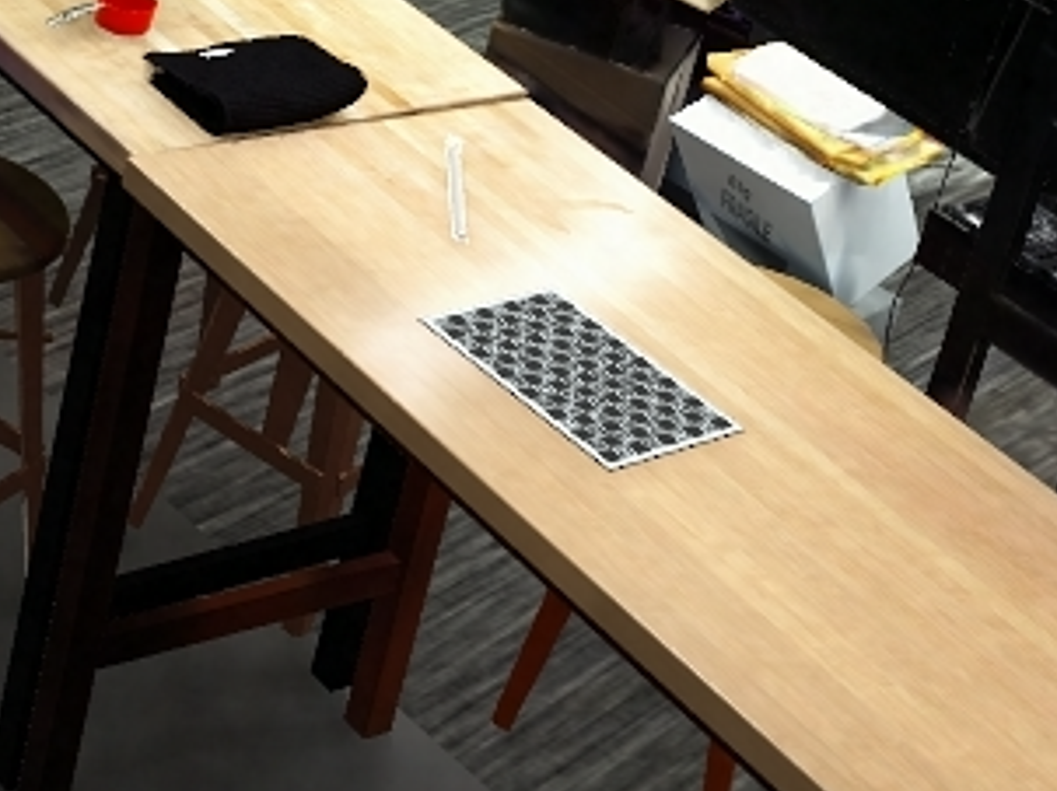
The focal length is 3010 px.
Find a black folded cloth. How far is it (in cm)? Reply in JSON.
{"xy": [250, 92], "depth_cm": 350.1}
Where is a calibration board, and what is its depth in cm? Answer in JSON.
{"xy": [645, 404], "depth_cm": 312.1}
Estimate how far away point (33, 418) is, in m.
4.020
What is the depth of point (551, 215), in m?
3.473
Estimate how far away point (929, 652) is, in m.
2.817
